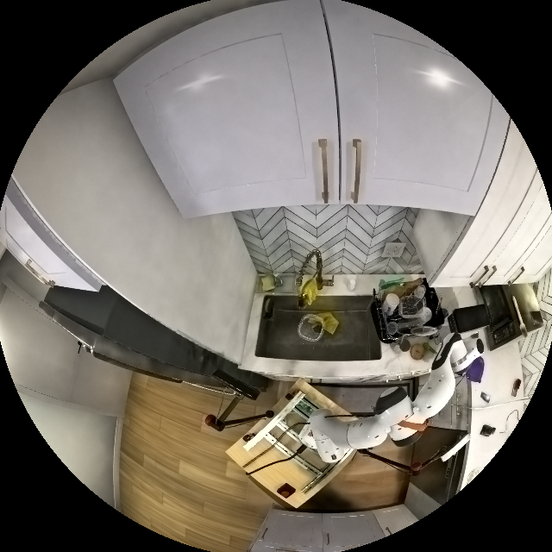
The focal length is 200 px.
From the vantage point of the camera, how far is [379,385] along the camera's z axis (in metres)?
1.499

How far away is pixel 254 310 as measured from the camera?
3.935ft

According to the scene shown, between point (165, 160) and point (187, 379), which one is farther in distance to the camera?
point (187, 379)

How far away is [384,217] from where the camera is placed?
31.69 inches

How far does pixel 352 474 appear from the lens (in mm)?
1033

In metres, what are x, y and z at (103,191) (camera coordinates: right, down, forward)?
(-0.359, -0.175, 0.265)

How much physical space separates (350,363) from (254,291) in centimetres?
72.8

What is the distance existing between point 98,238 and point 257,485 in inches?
89.63

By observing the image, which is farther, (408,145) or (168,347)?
(168,347)

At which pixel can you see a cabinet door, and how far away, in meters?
[483,229], 0.365 meters

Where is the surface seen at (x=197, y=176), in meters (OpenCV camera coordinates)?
(-0.195, -0.249, 0.418)

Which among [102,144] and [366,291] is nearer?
[102,144]

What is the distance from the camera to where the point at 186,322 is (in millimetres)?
579

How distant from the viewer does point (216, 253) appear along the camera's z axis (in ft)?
2.573

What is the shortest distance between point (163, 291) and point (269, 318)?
0.825m

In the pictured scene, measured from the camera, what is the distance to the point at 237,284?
0.999 metres

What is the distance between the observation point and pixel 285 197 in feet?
1.471

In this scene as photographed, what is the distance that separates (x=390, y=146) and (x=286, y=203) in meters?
0.284
